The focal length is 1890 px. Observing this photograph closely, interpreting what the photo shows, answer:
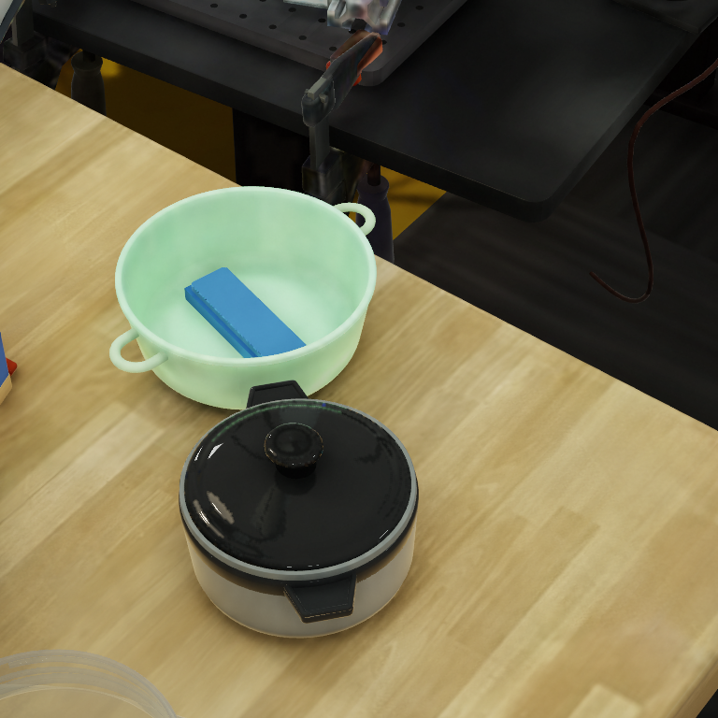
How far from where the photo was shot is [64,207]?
1.249 metres

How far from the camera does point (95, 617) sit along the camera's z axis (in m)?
1.013

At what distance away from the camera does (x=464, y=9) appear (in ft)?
4.597

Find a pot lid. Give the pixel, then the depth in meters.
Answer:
(274, 471), 0.986 meters

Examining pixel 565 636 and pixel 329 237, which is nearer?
pixel 565 636

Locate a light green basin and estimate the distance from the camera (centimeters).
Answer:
(313, 299), 118.1 centimeters

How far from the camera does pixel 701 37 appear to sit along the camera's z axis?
2369 mm

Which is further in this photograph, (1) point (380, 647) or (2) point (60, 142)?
(2) point (60, 142)

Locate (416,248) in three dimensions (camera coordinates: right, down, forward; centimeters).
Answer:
(7.1, -13.7, 234.9)

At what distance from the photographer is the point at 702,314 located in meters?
2.263

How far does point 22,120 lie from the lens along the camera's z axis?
131.4 cm

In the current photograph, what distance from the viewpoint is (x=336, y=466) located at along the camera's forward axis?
3.250 feet

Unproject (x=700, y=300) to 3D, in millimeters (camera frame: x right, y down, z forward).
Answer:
(411, -70, 2280)

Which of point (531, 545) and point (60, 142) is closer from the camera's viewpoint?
point (531, 545)

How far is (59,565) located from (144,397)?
131mm

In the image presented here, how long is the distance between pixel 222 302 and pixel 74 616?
0.235 m

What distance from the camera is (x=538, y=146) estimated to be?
4.220 ft

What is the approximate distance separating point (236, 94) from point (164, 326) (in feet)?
0.793

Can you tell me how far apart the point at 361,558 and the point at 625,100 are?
1.618 ft

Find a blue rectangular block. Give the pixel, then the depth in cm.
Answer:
(215, 287), 116.8 cm
